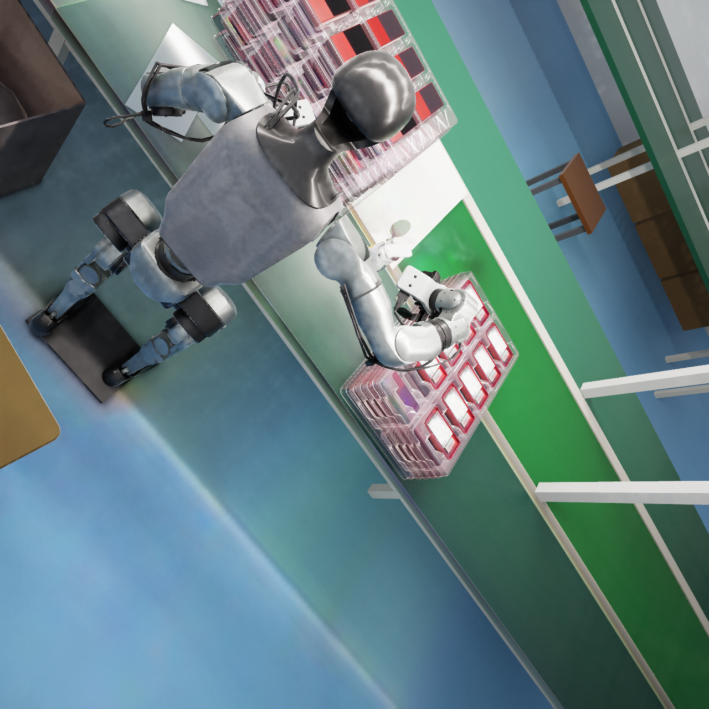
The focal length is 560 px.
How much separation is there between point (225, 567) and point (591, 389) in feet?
4.49

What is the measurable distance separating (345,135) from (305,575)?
1599mm

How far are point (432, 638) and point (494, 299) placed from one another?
1.48 metres

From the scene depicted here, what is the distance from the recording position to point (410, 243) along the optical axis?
1491 millimetres

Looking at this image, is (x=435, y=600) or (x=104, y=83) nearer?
(x=104, y=83)

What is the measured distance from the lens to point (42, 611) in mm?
1440

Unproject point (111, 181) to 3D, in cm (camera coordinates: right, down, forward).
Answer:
(-77.0, -54.6, 176.2)

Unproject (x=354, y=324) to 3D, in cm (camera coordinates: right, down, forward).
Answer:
(0.0, -4.8, 89.9)

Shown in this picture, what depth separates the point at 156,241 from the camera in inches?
40.60

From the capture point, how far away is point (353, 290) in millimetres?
886

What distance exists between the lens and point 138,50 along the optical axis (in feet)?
3.51

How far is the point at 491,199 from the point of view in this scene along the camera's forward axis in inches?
71.17

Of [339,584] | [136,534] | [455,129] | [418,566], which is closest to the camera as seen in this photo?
[136,534]

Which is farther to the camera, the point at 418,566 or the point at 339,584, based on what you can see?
the point at 418,566

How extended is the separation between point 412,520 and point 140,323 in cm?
136.1

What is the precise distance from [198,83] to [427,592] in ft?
7.03

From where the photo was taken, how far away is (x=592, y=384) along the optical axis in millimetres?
1950

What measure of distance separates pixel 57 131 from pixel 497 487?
145.6 cm

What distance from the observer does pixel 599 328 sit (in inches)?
84.88

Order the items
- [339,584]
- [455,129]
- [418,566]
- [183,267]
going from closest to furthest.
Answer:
[183,267]
[455,129]
[339,584]
[418,566]

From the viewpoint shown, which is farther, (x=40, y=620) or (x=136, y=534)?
(x=136, y=534)

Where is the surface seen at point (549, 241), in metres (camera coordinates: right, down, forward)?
(0.708, -0.409, 2.018)

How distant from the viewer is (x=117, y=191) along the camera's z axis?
1770 millimetres
